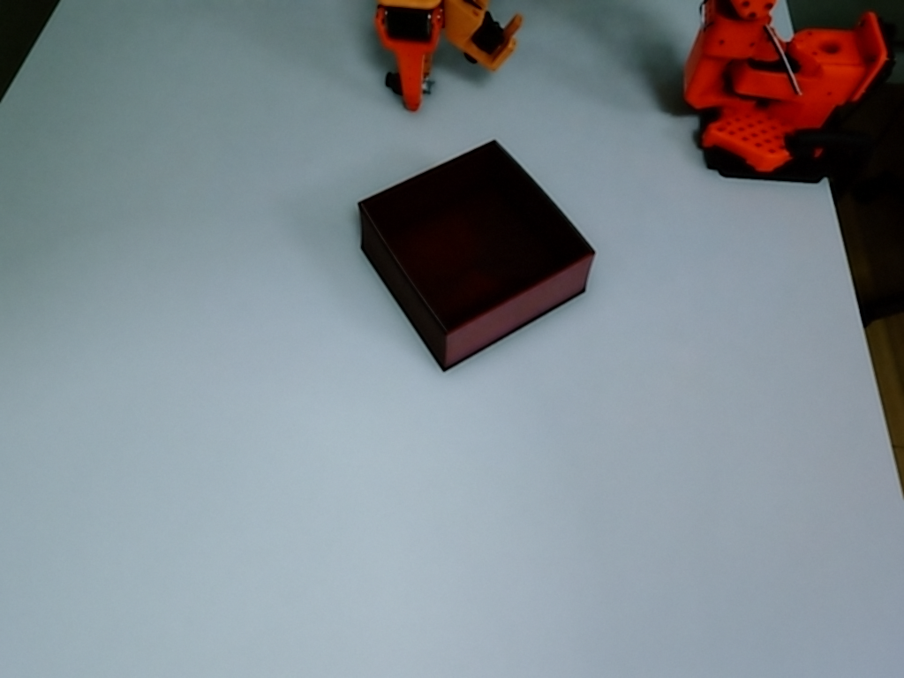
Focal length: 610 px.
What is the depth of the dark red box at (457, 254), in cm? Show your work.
Actual size ~ 12.9 cm
Endpoints: (390, 293), (553, 200)
Apparent size = sqrt((553 - 390)**2 + (293 - 200)**2) = 188 px
Distance from the camera = focal length * actual size / apparent size = 610 * 12.9 / 188 = 41.9 cm
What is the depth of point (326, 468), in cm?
38.3
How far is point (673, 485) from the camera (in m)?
0.377
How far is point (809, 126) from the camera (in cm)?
47.5
